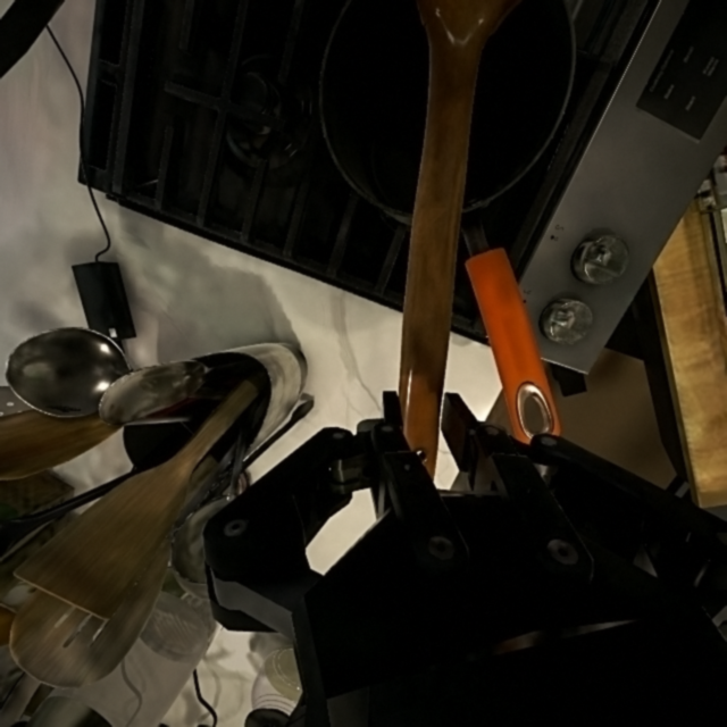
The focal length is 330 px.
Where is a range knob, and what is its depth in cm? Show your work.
Pixel: (560, 328)
Endpoints: (543, 313), (589, 328)
Size in pixels = √((589 - 543)² + (328 - 313)²) = 48 px
Real size ≈ 5.1 cm
Depth = focal length × real size / size in pixels = 330 × 5.1 / 48 = 35.1 cm
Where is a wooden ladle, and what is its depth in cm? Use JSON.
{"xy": [427, 298], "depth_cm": 14.1}
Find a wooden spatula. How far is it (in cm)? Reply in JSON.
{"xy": [106, 535], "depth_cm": 22.1}
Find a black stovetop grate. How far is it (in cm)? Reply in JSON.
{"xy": [125, 161], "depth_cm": 40.2}
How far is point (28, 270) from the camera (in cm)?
50.8
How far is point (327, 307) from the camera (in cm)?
42.5
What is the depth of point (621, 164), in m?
0.329
